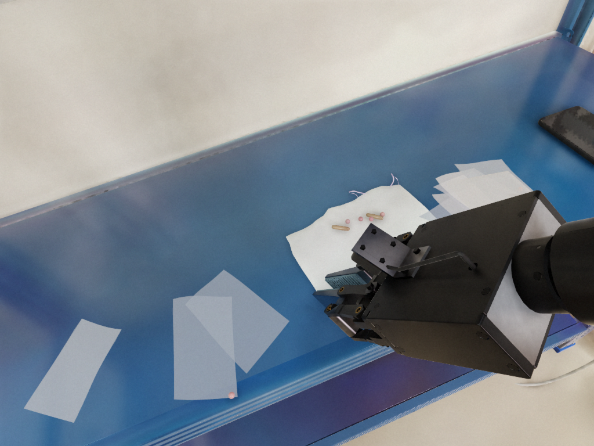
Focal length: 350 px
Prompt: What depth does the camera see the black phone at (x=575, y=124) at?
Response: ~50.7 cm

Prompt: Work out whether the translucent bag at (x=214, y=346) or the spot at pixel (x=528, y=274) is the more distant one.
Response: The translucent bag at (x=214, y=346)

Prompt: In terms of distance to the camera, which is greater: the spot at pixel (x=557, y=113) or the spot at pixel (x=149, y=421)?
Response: The spot at pixel (x=557, y=113)

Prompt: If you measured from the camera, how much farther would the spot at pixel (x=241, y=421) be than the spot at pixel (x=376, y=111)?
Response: ~23.8 cm

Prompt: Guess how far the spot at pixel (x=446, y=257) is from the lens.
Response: ~19.5 cm

